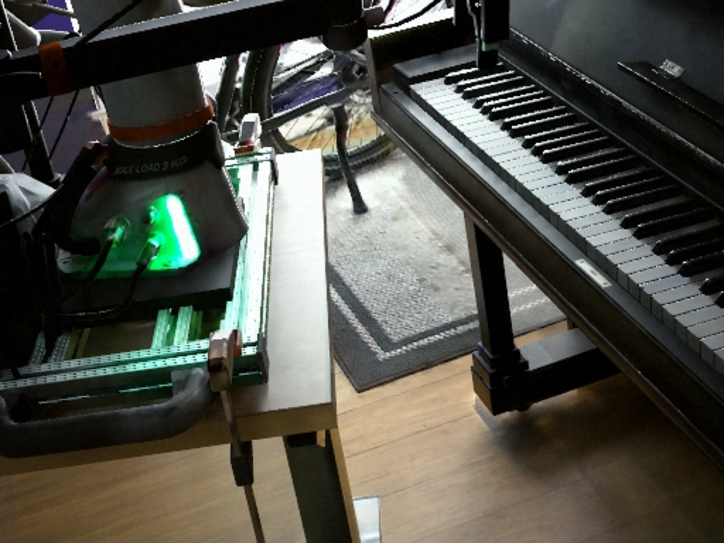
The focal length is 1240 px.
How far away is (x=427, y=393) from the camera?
8.131 feet

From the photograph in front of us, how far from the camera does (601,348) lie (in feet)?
4.471

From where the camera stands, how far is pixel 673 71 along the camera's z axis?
149.0 cm

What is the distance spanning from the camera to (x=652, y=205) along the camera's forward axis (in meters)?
1.448

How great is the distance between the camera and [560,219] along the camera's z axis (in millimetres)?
1455

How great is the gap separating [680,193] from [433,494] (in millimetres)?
934

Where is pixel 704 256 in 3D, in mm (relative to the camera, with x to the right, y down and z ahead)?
(361, -16, 1309)

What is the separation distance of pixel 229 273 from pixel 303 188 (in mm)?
310

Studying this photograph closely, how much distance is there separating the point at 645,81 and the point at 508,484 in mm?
950

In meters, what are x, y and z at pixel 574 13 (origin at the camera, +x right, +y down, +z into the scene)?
(0.293, -0.355, 1.713)

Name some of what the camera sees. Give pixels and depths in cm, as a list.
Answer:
- white piano key (509, 164): 159.1 cm

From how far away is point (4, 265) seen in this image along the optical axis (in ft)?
4.210

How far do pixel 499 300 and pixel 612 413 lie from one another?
0.339m

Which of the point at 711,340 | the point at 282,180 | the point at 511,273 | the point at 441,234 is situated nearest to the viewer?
the point at 711,340

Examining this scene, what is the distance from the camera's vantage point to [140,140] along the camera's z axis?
1.333 meters

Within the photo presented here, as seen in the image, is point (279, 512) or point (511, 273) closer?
point (279, 512)

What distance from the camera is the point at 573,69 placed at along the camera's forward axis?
1656 millimetres

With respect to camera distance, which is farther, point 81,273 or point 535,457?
point 535,457
